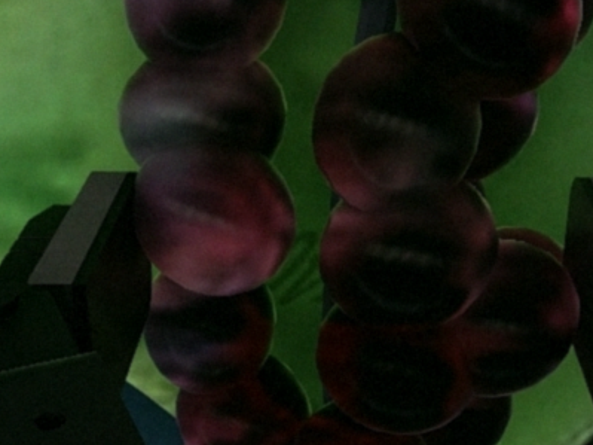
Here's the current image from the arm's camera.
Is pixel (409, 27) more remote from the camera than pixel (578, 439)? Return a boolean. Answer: False
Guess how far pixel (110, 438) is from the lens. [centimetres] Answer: 8.5
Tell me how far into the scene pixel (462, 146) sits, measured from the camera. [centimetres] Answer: 12.8
